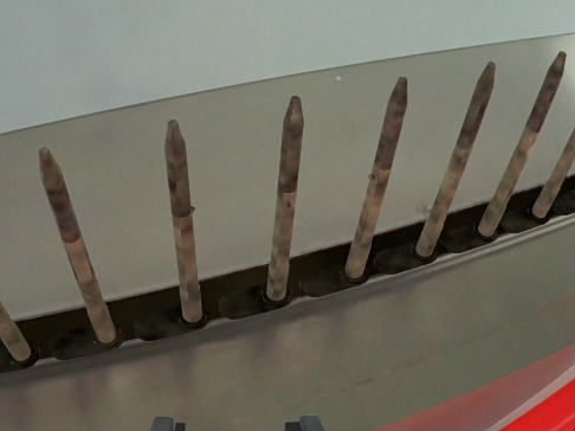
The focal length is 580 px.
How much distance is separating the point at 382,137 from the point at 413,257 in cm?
12.4

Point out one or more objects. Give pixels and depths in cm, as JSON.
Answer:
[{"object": "pin rack", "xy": [528, 136], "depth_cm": 31.5}]

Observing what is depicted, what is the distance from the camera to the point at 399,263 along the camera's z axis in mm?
366

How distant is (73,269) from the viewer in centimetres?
25.7

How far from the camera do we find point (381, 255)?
1.212 feet

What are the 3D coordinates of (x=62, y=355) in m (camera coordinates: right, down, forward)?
(-0.126, 0.081, 0.306)

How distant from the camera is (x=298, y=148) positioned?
249 mm

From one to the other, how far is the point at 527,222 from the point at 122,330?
284 millimetres

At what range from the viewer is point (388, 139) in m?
0.268

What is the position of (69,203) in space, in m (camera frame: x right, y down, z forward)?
(-0.089, -0.005, 0.227)

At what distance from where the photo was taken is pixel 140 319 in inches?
12.85

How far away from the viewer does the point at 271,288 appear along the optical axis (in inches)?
13.05

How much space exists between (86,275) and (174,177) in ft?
0.231

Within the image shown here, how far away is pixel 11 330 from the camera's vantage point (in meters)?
0.276
